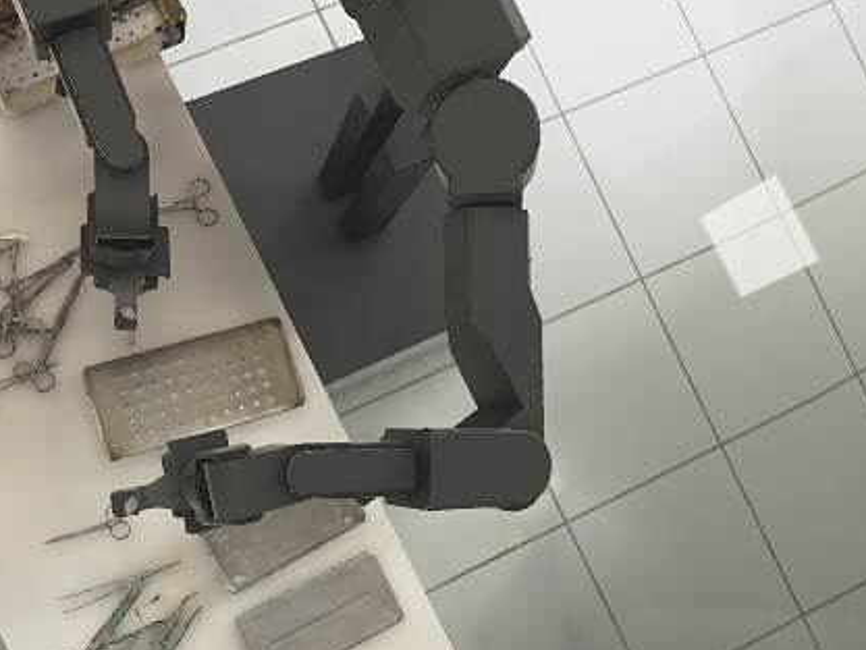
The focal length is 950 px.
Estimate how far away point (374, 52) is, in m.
1.110
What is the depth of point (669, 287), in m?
2.282
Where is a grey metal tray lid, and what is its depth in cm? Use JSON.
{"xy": [275, 644], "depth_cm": 120.2}
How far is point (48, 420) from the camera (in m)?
1.186
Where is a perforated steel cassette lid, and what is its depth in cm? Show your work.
Pixel: (115, 443)
Opposite edges: (93, 416), (292, 357)
Size in the image = sqrt((292 - 93)**2 + (416 - 357)**2) = 208 px
Physical size ~ 26.7 cm
Depth = focal length * physical size / size in the image = 950 * 26.7 / 208 = 121.9 cm
